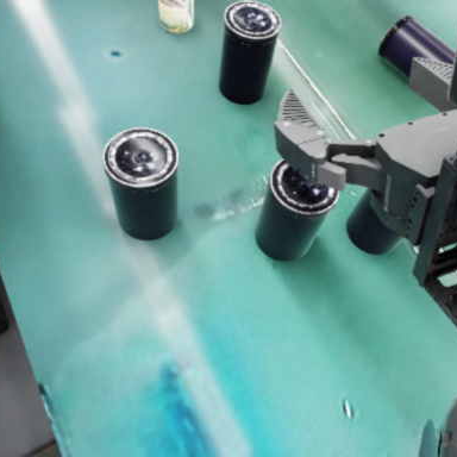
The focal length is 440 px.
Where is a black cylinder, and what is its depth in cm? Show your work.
Location: (154, 171)
Edge pixels: (109, 183), (178, 183)
Span in pixels = 178 - 109 = 69 px
Actual span: about 5.8 cm
Depth = focal length * actual span / span in pixels = 440 * 5.8 / 69 = 37.0 cm
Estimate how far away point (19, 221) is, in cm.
43.5
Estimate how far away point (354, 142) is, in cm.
29.9
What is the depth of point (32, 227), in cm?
43.4
